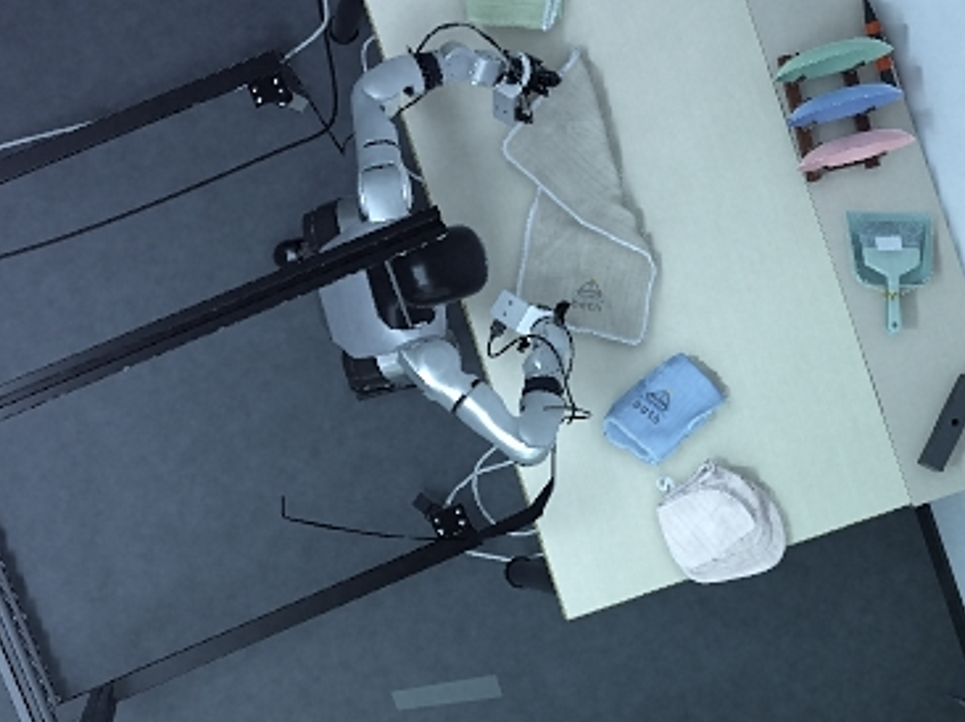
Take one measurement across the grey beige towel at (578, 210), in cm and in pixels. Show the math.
True size ≈ 44.8 cm
Edge pixels: (565, 63), (590, 334)
Size in the image = √((590 - 565)² + (334 - 63)²) = 272 px
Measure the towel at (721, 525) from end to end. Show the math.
True size ≈ 19.7 cm
Edge pixels: (701, 463), (739, 577)
Size in the image = √((739 - 701)² + (577 - 463)²) = 120 px
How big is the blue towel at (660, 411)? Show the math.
True size ≈ 18.4 cm
Edge pixels: (622, 447), (703, 372)
Size in the image = √((703 - 622)² + (447 - 372)²) = 110 px
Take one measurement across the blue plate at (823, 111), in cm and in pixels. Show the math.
True size ≈ 17.2 cm
Edge pixels: (791, 115), (896, 89)
Size in the image = √((896 - 791)² + (115 - 89)²) = 108 px
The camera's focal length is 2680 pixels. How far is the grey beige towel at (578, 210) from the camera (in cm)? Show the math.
Distance from the camera = focal length · true size / size in the image = 2680 · 44.8 / 272 = 441.4 cm
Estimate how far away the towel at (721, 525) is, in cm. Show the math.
Distance from the camera = focal length · true size / size in the image = 2680 · 19.7 / 120 = 440.0 cm
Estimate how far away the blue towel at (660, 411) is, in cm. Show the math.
Distance from the camera = focal length · true size / size in the image = 2680 · 18.4 / 110 = 448.3 cm
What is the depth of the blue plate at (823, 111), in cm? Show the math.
Distance from the camera = focal length · true size / size in the image = 2680 · 17.2 / 108 = 426.8 cm
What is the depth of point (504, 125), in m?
4.437
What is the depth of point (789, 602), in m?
5.223
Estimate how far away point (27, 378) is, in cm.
329.9
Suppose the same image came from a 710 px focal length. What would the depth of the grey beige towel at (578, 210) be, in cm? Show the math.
Distance from the camera = focal length · true size / size in the image = 710 · 44.8 / 272 = 116.9 cm
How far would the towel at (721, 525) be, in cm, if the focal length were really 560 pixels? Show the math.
Distance from the camera = focal length · true size / size in the image = 560 · 19.7 / 120 = 91.9 cm
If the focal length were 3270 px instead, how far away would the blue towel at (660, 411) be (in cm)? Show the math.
Distance from the camera = focal length · true size / size in the image = 3270 · 18.4 / 110 = 547.0 cm
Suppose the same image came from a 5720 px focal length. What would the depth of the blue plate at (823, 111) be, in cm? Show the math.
Distance from the camera = focal length · true size / size in the image = 5720 · 17.2 / 108 = 911.0 cm
